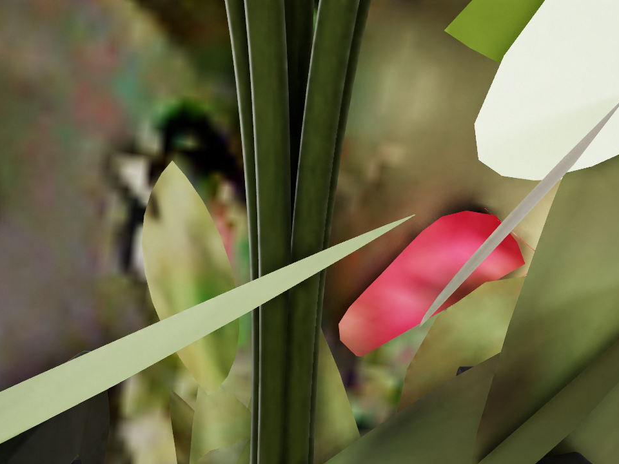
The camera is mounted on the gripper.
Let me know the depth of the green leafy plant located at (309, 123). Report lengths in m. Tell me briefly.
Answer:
The green leafy plant located at (309, 123) sits 0.083 metres from the camera.
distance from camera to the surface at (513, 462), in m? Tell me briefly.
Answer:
Measured from the camera, the surface at (513, 462) is 0.074 metres away.
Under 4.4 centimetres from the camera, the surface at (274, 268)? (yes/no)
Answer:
no
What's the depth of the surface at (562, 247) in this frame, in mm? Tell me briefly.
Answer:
From where the picture was taken, the surface at (562, 247) is about 79 millimetres away.
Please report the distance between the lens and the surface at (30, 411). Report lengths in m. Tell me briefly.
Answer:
The surface at (30, 411) lies at roughly 0.060 metres from the camera.
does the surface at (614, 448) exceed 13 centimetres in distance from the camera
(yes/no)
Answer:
no
